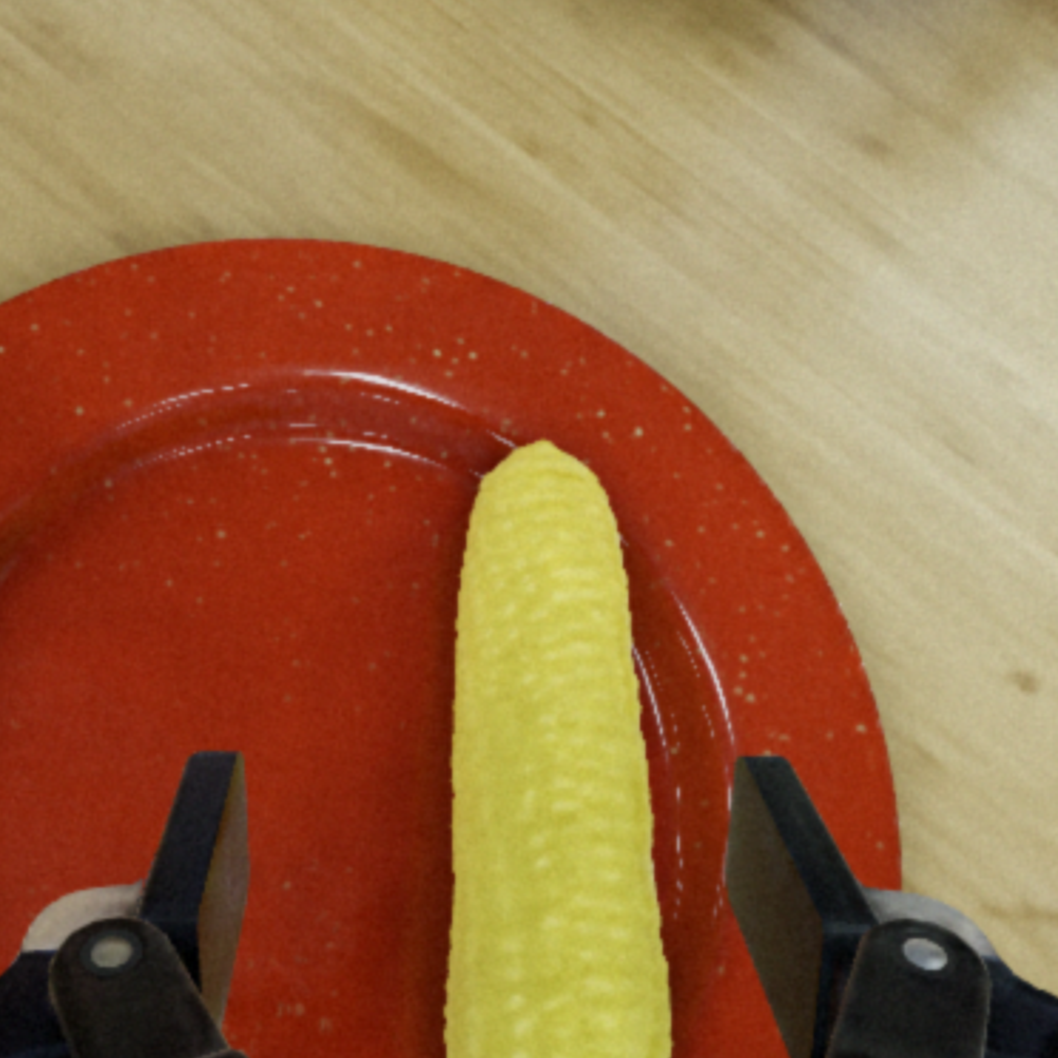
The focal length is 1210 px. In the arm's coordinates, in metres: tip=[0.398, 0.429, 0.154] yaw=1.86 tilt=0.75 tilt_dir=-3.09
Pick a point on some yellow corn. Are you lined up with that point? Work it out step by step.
Yellow corn: at (550, 587)
Where the gripper would land if lowered vertically: (353, 869)
Error right in the picture ≈ 0.035 m
Error up in the picture ≈ 0.055 m
Picture right, in the arm's axes = (cos(yaw), sin(yaw)) = (cos(1.86), sin(1.86)) = (-0.285, 0.958)
Picture up, in the arm's axes = (-sin(yaw), cos(yaw)) = (-0.958, -0.285)
Move = error right × picture right + error up × picture up = 0.035 × (-0.285, 0.958) + 0.055 × (-0.958, -0.285) = (-0.063, 0.018) m
Goal = tip + move = (0.398, 0.429) + (-0.063, 0.018) = (0.335, 0.447) m
Distance to move = √((-0.063)² + 0.018²) = 0.066 m
Lined up (within 0.02 m)? 0.066 ≥ 0.02, so no
